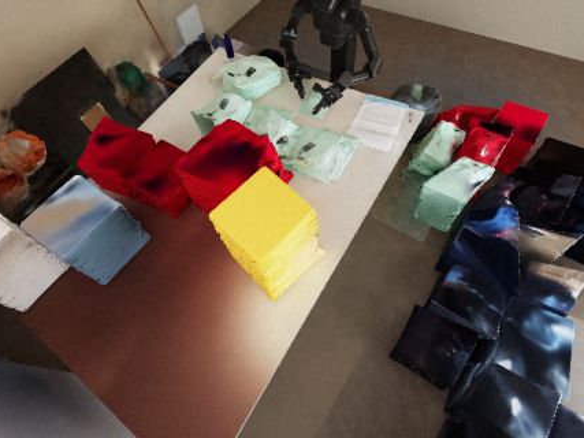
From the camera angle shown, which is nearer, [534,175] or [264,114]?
[264,114]

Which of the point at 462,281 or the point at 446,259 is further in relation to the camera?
the point at 446,259

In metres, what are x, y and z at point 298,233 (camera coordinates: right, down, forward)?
(0.029, 0.064, 1.549)

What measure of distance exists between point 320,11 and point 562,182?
7.143 feet

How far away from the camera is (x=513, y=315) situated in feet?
7.45

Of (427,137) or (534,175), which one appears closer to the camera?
(534,175)

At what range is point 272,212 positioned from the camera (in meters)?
1.53

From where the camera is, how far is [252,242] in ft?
4.82

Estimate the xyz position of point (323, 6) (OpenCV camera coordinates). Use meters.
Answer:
(0.199, -1.355, 2.213)

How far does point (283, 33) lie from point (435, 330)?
242.4 centimetres

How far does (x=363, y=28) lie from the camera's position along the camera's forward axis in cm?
223.6

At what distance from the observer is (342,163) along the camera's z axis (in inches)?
88.79

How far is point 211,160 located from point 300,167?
64.0 centimetres

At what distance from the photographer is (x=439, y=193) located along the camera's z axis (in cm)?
264.4

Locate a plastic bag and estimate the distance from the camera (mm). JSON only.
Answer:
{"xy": [375, 114], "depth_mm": 2454}

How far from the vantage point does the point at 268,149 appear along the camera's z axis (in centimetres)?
187.7

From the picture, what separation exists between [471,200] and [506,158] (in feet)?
1.61

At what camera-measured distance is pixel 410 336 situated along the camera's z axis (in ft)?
7.74
